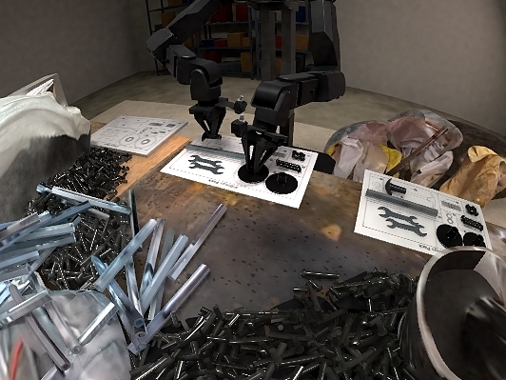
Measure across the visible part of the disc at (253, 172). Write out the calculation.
True size: about 7.4 cm
Edge pixels: (238, 172), (268, 172)
Size in the image = 268 - 238 = 30 px
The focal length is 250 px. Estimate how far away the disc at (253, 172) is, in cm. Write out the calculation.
Distance = focal length * true size / size in the image = 250 * 7.4 / 30 = 61.7 cm
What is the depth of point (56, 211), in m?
0.422
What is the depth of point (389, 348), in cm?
21.0
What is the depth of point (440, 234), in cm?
40.0
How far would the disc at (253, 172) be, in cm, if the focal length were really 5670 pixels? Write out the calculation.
Distance = focal length * true size / size in the image = 5670 * 7.4 / 30 = 1398.6 cm
